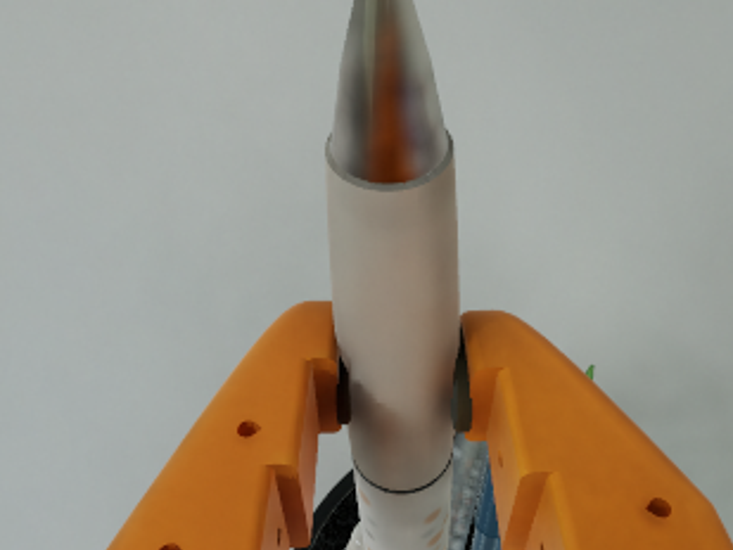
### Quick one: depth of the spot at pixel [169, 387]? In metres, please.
The camera is 0.303 metres from the spot at pixel [169, 387].

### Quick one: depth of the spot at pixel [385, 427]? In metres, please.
The camera is 0.068 metres from the spot at pixel [385, 427].

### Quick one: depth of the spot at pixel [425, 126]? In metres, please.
The camera is 0.045 metres from the spot at pixel [425, 126].

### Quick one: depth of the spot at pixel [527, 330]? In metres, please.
The camera is 0.065 metres from the spot at pixel [527, 330].

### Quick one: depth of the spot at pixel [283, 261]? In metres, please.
The camera is 0.324 metres from the spot at pixel [283, 261].

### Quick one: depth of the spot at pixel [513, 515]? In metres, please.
The camera is 0.058 metres from the spot at pixel [513, 515].

